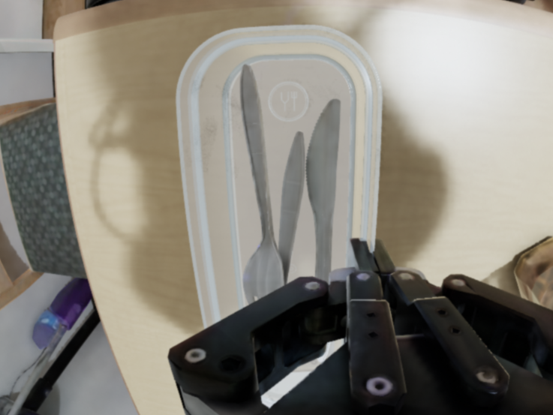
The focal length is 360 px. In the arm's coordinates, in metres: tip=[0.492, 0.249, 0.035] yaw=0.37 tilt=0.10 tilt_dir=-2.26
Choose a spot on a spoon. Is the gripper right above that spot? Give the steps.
Spoon: at (290, 219)
Going straight down, the gripper lands at: (354, 192)
Offset right in the picture ≈ -0.038 m
Offset up in the picture ≈ 0.010 m, ignoring height (the point only appears below the landing spot because of the viewpoint)
Picture right, in the arm's axes = (cos(yaw), sin(yaw)) = (cos(0.37), sin(0.37)) = (0.932, 0.362)
Picture up, in the arm's axes = (-sin(yaw), cos(yaw)) = (-0.362, 0.932)
Move = offset right × picture right + offset up × picture up = -0.038 × (0.932, 0.362) + 0.010 × (-0.362, 0.932) = (-0.039, -0.004) m
New position = tip + move = (0.492, 0.249) + (-0.039, -0.004) = (0.453, 0.245) m
Length of the move = √((-0.039)² + (-0.004)²) = 0.039 m
Lined up (within 0.02 m)? 0.039 ≥ 0.02, so no
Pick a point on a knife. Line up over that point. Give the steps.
Knife: at (319, 142)
Going straight down, the gripper lands at: (354, 192)
Offset right in the picture ≈ -0.024 m
Offset up in the picture ≈ 0.050 m
Picture right, in the arm's axes = (cos(yaw), sin(yaw)) = (cos(0.37), sin(0.37)) = (0.932, 0.362)
Picture up, in the arm's axes = (-sin(yaw), cos(yaw)) = (-0.362, 0.932)
Move = offset right × picture right + offset up × picture up = -0.024 × (0.932, 0.362) + 0.050 × (-0.362, 0.932) = (-0.040, 0.038) m
New position = tip + move = (0.492, 0.249) + (-0.040, 0.038) = (0.452, 0.287) m
Length of the move = √((-0.040)² + 0.038²) = 0.055 m
Lined up to begin with (within 0.02 m)? 0.055 ≥ 0.02, so no
